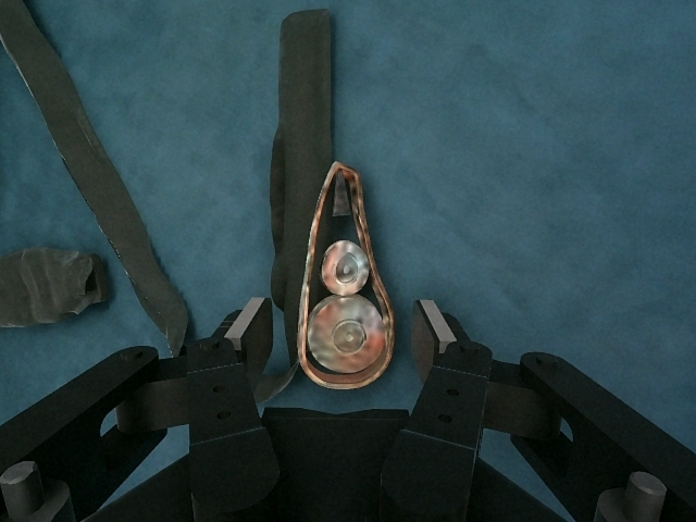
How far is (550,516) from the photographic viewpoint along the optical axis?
0.201 ft

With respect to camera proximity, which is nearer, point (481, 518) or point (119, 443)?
point (481, 518)

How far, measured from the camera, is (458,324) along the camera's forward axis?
138mm

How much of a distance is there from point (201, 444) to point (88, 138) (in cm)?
20.0

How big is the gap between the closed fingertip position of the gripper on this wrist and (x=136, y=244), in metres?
0.122

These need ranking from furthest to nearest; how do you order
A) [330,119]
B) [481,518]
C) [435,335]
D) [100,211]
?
[100,211]
[330,119]
[435,335]
[481,518]

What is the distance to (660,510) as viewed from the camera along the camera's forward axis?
6.6 centimetres

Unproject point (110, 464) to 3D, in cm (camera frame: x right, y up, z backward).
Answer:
(-5.5, -4.7, -9.4)

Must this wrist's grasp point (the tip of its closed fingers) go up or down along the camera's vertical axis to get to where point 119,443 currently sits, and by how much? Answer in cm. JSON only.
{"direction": "down", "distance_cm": 2.1}

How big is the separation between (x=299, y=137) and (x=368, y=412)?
0.391 feet

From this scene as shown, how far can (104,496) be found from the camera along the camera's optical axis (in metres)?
0.089

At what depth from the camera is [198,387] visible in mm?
82

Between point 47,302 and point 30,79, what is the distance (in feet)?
0.383

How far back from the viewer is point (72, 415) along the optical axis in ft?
0.264

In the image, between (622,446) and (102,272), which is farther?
(102,272)

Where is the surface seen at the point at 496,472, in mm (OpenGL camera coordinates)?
(26, -37, -70)

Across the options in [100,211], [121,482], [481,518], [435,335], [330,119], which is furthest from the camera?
[100,211]

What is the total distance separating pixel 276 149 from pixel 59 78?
0.132m

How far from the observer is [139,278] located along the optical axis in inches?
7.92

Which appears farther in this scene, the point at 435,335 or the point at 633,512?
the point at 435,335

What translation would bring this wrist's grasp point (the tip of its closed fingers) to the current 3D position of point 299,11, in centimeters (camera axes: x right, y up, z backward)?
(-1.7, 12.4, -0.8)

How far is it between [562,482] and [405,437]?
51mm

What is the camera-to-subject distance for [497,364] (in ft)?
0.368

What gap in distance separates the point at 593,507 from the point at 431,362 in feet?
0.166

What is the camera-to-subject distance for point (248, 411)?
0.245 feet

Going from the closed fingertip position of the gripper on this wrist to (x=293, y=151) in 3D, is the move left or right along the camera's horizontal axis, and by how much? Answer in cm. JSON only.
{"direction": "left", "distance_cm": 2.1}

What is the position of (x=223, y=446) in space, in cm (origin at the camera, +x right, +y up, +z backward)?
(-1.9, -2.9, -6.2)
